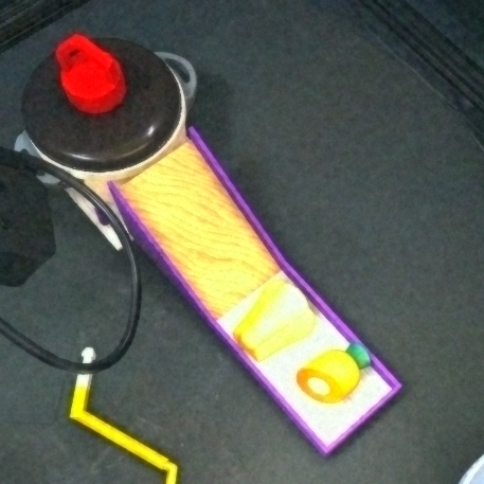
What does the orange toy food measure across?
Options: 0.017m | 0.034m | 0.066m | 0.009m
0.034m
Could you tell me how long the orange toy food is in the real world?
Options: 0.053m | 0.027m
0.053m
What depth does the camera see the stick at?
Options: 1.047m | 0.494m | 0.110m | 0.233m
0.494m
